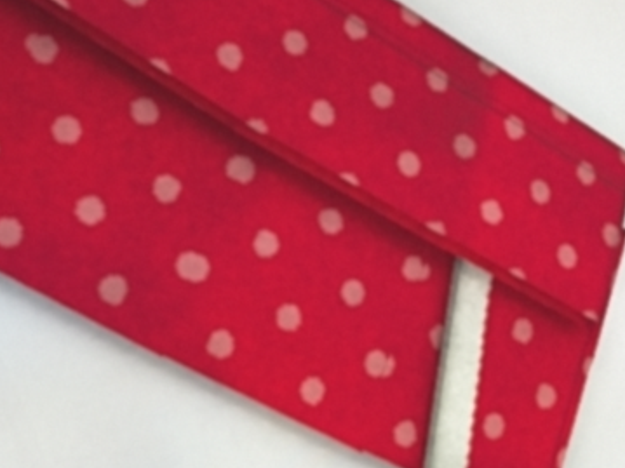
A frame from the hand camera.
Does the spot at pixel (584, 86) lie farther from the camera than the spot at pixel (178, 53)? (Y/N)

Y

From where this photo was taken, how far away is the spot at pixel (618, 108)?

roughly 439 mm

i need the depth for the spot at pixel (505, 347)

roughly 386 mm

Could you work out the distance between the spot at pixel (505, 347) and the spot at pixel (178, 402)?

roughly 120 mm

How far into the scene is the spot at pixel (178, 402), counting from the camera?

roughly 345 mm

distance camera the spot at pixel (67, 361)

roughly 330 mm

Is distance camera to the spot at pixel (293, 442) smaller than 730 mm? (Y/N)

Y

